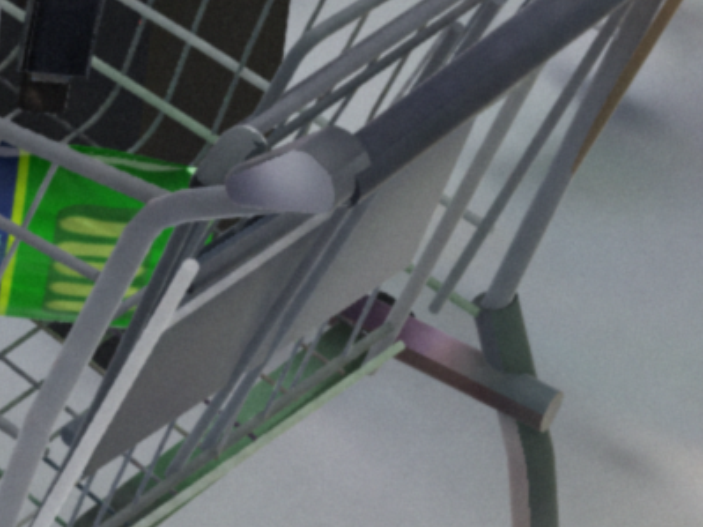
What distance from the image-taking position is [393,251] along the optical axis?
304.7 centimetres

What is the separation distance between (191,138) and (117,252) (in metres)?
0.916

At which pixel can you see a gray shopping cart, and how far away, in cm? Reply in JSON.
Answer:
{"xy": [293, 207], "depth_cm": 255.4}

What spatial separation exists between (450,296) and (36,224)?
21.9 cm

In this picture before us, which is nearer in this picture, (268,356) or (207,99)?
(268,356)

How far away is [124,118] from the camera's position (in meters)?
3.527

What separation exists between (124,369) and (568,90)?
0.381 metres

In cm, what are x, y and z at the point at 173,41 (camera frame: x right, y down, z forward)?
(-9.4, -11.8, 349.6)

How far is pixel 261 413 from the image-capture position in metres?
3.102

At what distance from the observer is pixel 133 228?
2.636 m

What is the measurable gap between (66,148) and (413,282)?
1.581 ft

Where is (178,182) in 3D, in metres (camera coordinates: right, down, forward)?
(-0.081, -0.038, 3.103)

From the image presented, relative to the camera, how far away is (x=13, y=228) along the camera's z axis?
2.726 metres

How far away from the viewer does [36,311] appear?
10.333ft

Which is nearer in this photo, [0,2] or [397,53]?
[397,53]

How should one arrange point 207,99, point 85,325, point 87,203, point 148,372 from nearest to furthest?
point 85,325 → point 148,372 → point 87,203 → point 207,99

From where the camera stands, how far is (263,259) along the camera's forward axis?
288.7cm

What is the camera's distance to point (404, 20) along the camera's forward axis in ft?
8.877
